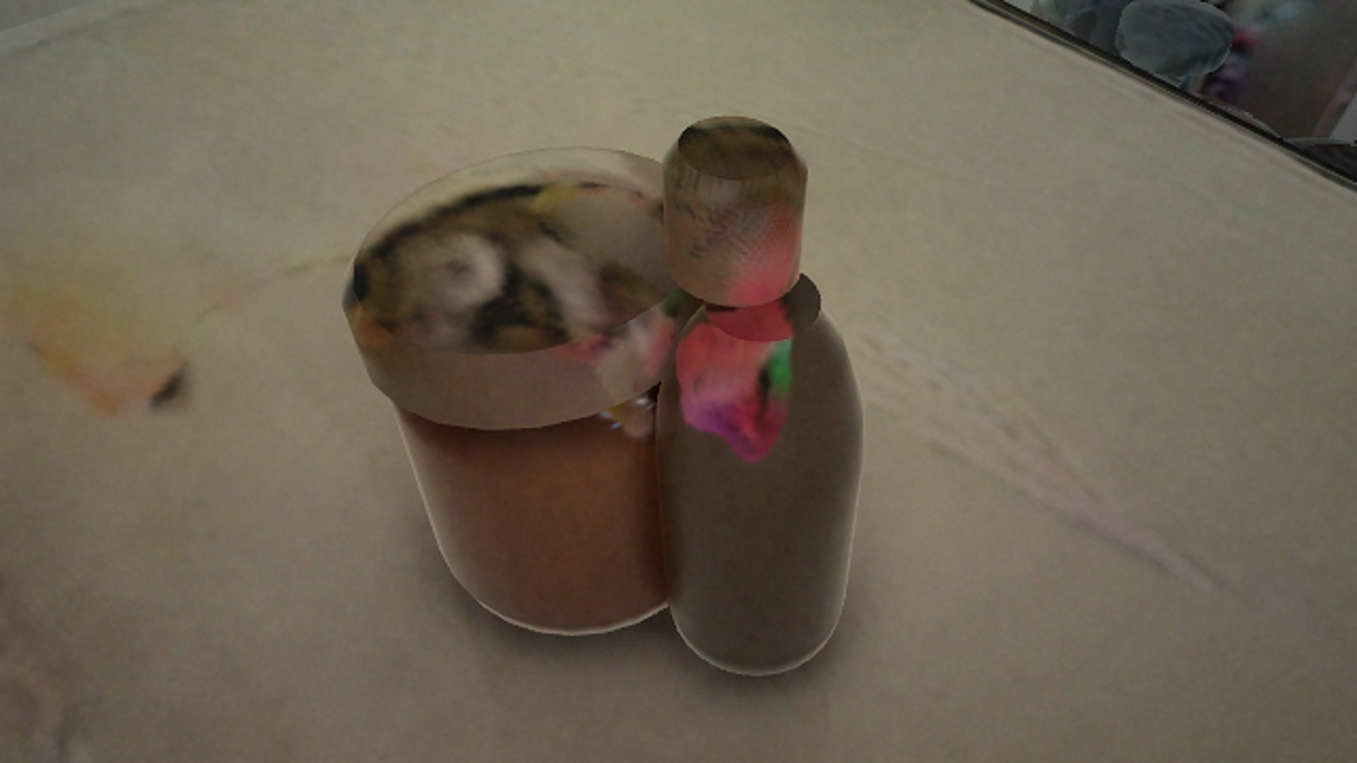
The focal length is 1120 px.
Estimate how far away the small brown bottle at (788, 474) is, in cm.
20.8
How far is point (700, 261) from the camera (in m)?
0.171
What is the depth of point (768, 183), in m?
0.162
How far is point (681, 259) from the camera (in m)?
0.174
